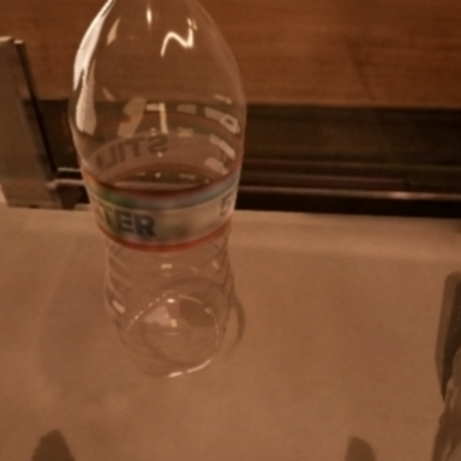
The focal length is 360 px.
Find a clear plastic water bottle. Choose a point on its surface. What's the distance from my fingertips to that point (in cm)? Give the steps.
Where the fingertips would meet: pixel (167, 303), depth ≈ 10.7 cm
Clear plastic water bottle: pixel (174, 263), depth ≈ 14.4 cm
Ahead = object depth - fingertip depth = 14.4 - 10.7 = 3.7 cm
Right of the fingertips ≈ 0.0 cm
Down from the fingertips ≈ -0.8 cm
Total distance = sqrt(ahead^2 + right^2 + down^2) = sqrt(3.7^2 + 0.0^2 + (-0.8)^2) = 3.8 cm
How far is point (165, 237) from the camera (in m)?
0.132
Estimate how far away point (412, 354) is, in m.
0.215
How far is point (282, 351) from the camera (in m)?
0.217
